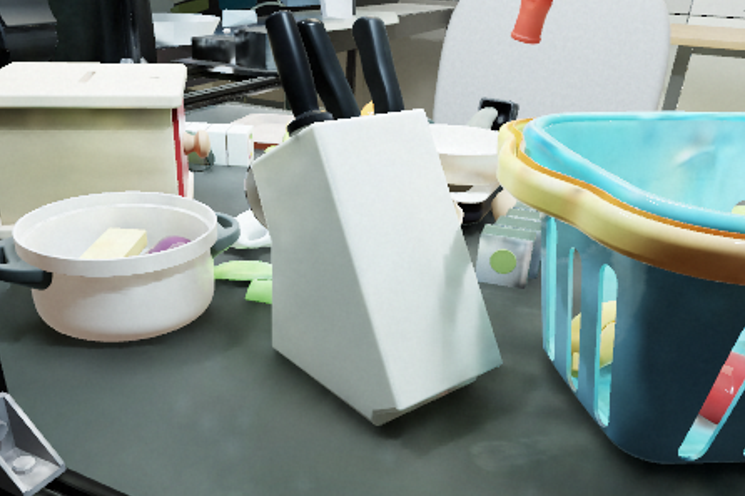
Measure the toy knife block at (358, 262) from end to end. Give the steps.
True span ~ 13.7 cm
Opposite edges: (316, 123), (405, 412)
Span in pixels = sqrt((405 - 316)**2 + (412 - 123)**2) = 302 px
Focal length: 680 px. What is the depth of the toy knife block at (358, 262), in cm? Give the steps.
Depth = focal length * true span / span in pixels = 680 * 13.7 / 302 = 30.8 cm
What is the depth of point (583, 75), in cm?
134.8
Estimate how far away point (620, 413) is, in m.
0.305
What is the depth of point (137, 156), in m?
0.513
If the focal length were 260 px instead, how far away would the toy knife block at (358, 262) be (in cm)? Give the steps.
Depth = focal length * true span / span in pixels = 260 * 13.7 / 302 = 11.8 cm
